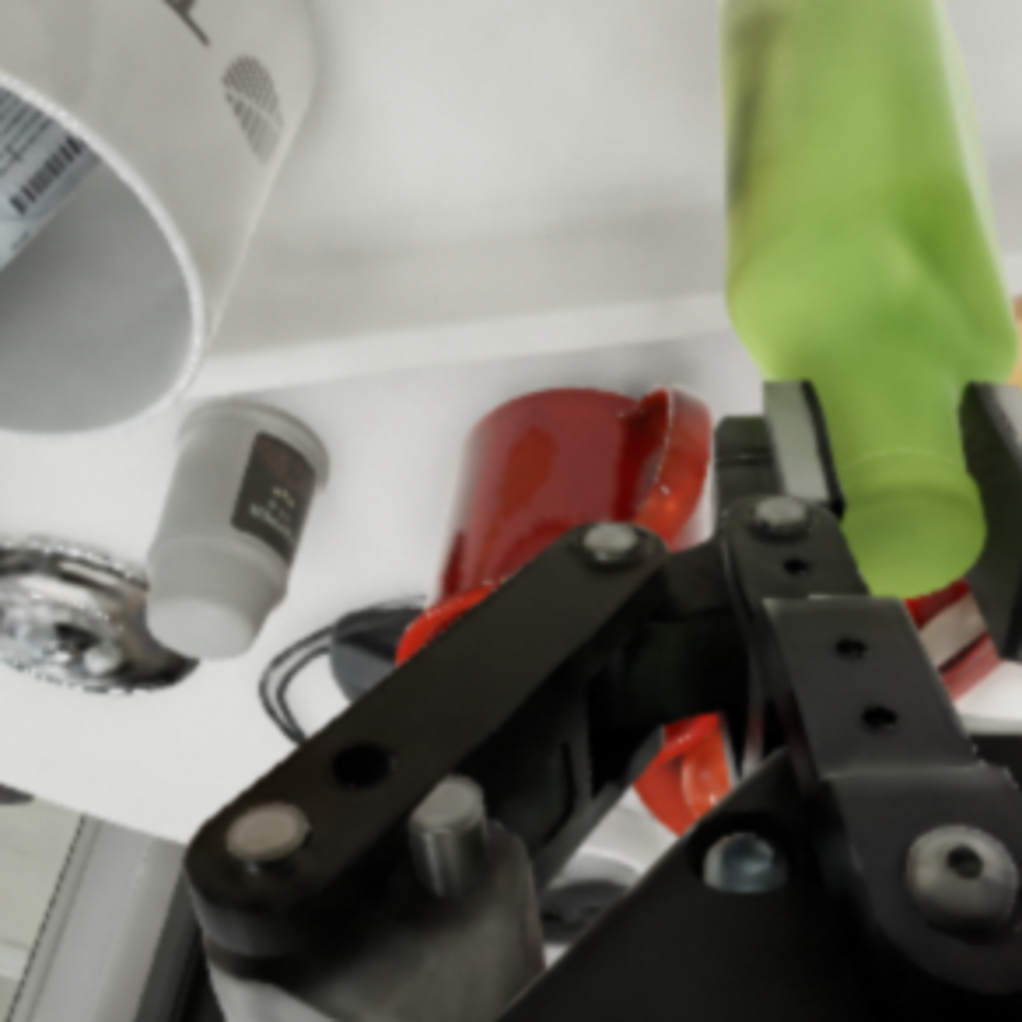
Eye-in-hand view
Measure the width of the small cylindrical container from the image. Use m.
0.039 m.
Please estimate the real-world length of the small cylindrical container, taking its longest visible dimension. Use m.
0.078 m.
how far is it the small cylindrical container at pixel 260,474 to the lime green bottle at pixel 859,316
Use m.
0.231 m.
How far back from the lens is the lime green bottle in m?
0.152 m.
